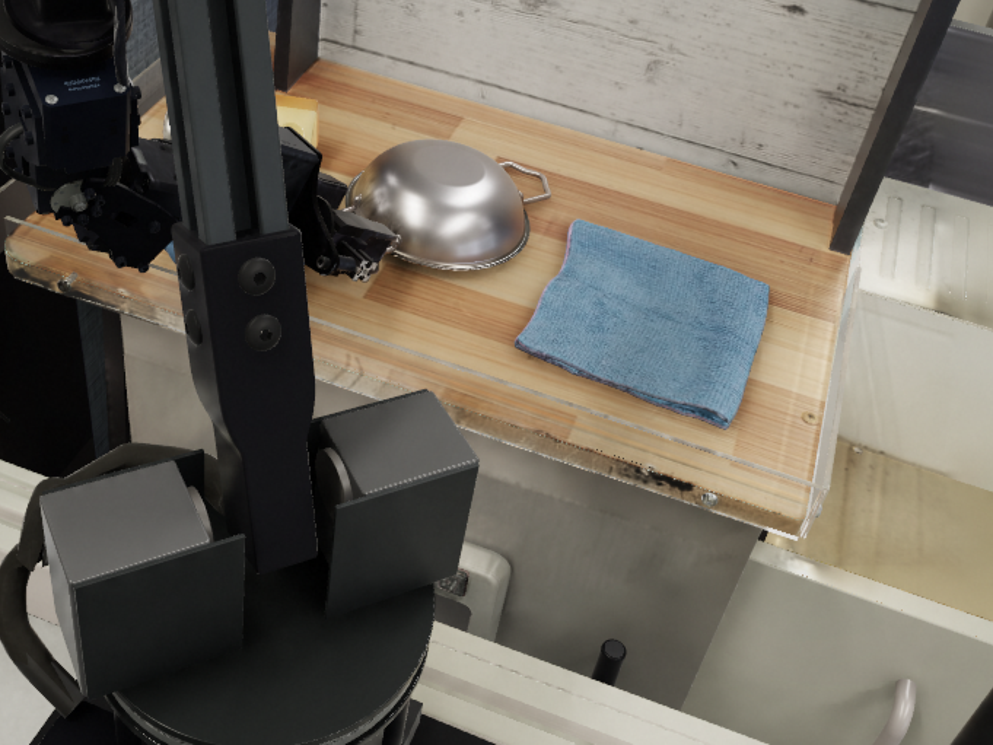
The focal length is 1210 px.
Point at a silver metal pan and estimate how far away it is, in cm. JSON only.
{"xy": [451, 197], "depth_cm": 58.8}
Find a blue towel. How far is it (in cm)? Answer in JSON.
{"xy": [589, 311], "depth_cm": 57.6}
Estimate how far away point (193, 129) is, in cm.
26.3
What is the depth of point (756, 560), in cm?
58.0
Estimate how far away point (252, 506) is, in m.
0.30
